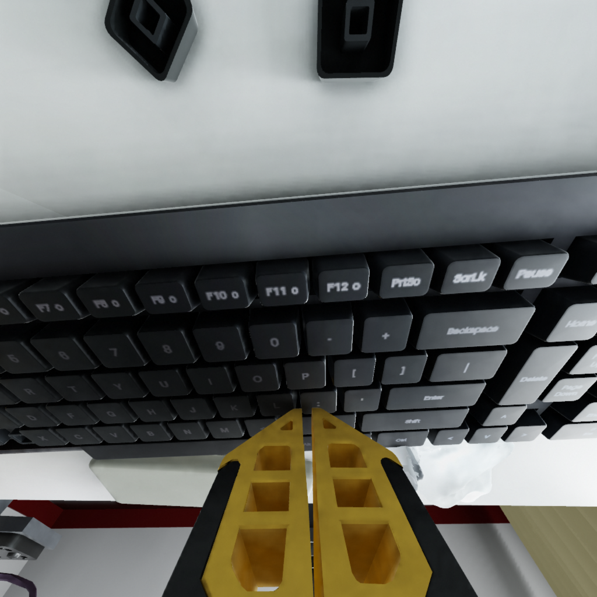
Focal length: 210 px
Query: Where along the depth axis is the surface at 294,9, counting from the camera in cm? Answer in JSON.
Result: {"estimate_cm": 5.0}
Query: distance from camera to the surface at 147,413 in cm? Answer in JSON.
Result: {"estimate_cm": 9.6}
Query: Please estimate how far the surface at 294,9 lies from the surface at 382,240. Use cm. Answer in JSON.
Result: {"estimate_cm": 5.9}
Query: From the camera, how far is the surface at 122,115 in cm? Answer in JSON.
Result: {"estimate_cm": 6.0}
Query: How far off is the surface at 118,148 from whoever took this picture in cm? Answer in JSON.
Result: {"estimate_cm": 6.4}
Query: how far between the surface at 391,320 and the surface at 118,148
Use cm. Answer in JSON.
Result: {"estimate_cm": 10.0}
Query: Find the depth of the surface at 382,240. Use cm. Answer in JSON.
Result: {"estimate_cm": 6.2}
